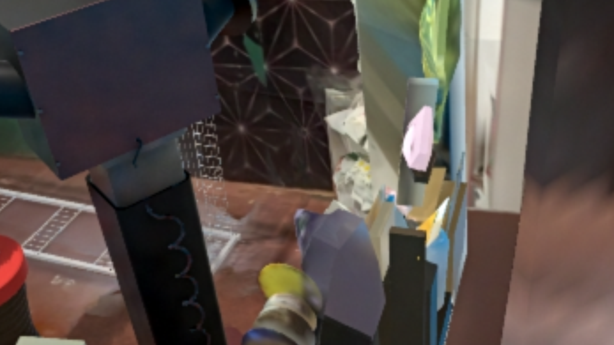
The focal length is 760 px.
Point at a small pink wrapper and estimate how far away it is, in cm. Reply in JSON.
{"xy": [418, 147], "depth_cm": 110.1}
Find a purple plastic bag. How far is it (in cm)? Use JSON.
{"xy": [344, 271], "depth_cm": 123.8}
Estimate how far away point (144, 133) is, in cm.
130.1
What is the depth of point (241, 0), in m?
1.347
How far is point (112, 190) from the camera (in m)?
1.347
